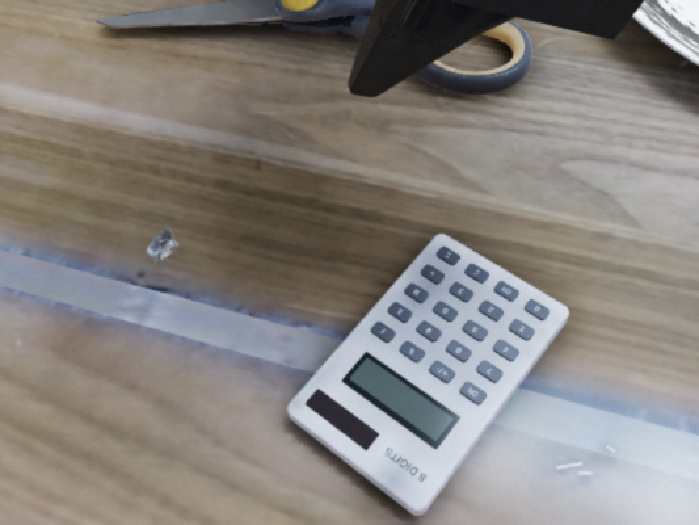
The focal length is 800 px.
From where the picture was taken, point (422, 13) is about 245 mm away.
Of the white calculator at (430, 377) and point (119, 261), the one farther from the camera is point (119, 261).
The estimated depth of point (15, 465) from the camera is 264 mm.
The estimated distance from point (125, 150) to the white calculator at (430, 377) is 164 mm.
In this image, the depth of point (158, 288) is roughly 296 mm.
